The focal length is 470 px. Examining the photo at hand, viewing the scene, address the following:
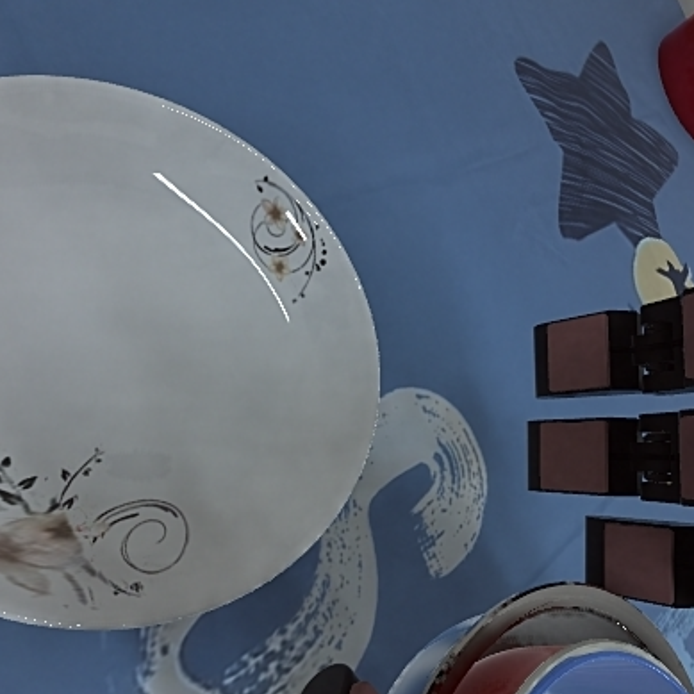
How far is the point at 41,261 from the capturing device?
158mm

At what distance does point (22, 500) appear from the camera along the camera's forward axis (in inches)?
5.00

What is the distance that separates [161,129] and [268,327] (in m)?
0.078

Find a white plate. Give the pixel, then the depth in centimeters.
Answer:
[132,339], 16.5 centimeters

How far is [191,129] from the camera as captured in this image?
181 millimetres

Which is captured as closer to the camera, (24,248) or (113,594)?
(113,594)

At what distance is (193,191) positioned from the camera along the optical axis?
0.620ft

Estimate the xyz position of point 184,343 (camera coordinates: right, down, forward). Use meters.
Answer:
(-0.062, 0.000, 0.175)

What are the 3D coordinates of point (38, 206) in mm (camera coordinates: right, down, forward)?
(-106, -46, 161)

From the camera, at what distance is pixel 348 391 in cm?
18.5

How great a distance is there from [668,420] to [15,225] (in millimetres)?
218

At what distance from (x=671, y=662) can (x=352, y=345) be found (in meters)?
0.157

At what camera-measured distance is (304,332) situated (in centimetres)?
19.6

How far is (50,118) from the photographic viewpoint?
16.0 centimetres

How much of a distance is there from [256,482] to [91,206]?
116 millimetres

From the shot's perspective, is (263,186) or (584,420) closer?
(584,420)

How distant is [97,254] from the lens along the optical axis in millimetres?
169

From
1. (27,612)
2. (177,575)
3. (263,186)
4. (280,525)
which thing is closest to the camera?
(27,612)
